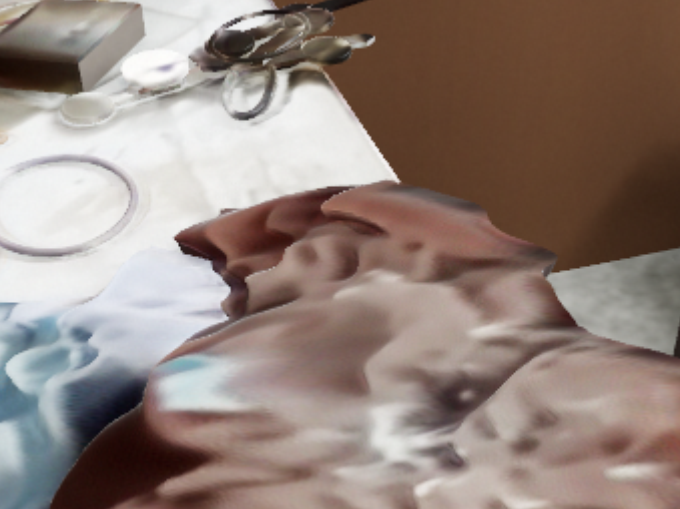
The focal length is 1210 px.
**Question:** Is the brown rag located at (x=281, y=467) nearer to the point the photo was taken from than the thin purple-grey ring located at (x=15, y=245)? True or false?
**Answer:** true

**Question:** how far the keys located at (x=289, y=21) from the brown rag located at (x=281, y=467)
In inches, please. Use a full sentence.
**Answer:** The straight-line distance between the keys located at (x=289, y=21) and the brown rag located at (x=281, y=467) is 8.5 inches.

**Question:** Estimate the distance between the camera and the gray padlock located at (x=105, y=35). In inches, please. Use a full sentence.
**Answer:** The depth of the gray padlock located at (x=105, y=35) is 16.1 inches.

